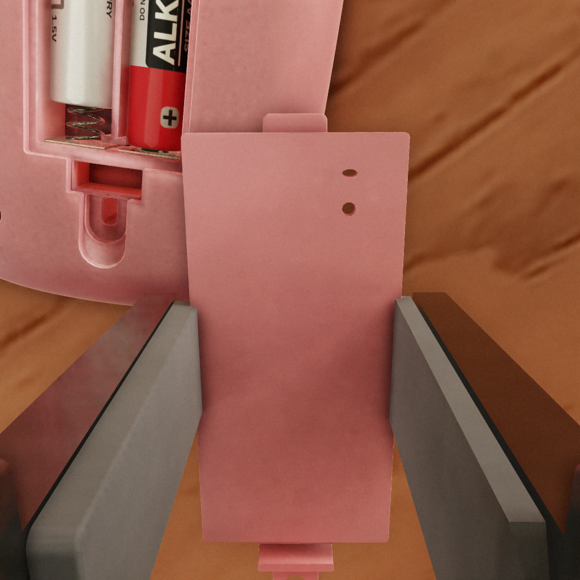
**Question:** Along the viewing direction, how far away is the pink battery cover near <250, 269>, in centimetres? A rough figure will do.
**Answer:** Roughly 7 cm.

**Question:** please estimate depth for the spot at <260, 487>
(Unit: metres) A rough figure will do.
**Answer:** 0.08 m from the camera.

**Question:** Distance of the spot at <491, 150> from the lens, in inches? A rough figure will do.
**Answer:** It's roughly 4 in from the lens.

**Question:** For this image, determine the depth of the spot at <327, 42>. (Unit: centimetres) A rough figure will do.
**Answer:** It's 9 cm away.

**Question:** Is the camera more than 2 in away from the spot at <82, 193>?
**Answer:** Yes

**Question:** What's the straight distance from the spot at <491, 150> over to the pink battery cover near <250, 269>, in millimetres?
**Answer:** approx 68 mm

